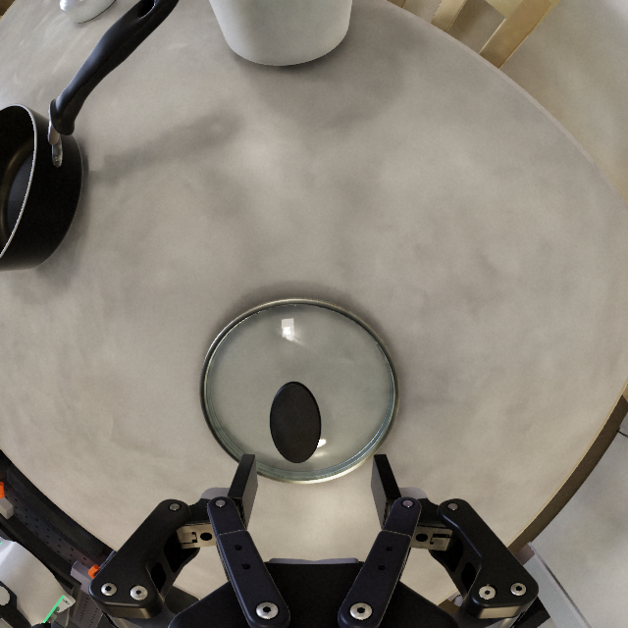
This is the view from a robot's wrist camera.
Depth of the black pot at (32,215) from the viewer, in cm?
The estimated depth of the black pot at (32,215) from the camera is 18.3 centimeters.
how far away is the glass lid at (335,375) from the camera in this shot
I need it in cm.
The distance between the lens and the glass lid at (335,375) is 23.6 centimeters.
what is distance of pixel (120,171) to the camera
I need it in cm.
Seen from the camera, pixel (120,171) lies at a depth of 24.3 centimeters.
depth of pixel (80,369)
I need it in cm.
Along the camera's viewing axis, pixel (80,369) is 26.7 centimeters out.
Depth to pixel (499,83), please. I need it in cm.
In this image, the depth of pixel (499,83) is roughly 22.9 centimeters.
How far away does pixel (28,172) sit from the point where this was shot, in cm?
Pixel (28,172) is at a depth of 23.5 centimeters.
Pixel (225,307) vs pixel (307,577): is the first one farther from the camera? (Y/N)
Y
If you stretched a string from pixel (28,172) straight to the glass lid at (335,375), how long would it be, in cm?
Measured point to point, pixel (28,172) and the glass lid at (335,375) are 39.6 centimeters apart.
